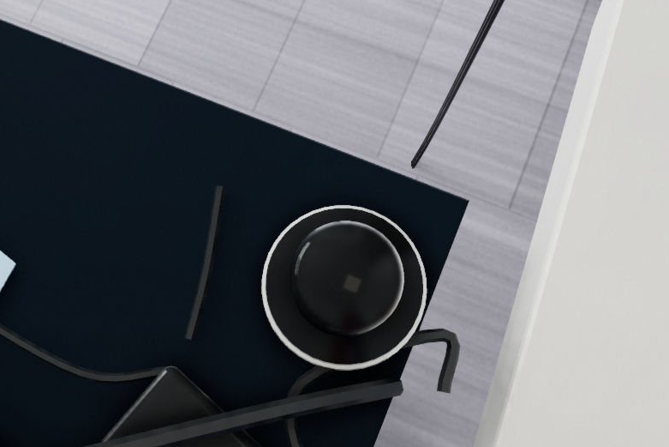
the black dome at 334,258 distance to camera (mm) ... 181
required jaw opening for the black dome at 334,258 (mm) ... 50
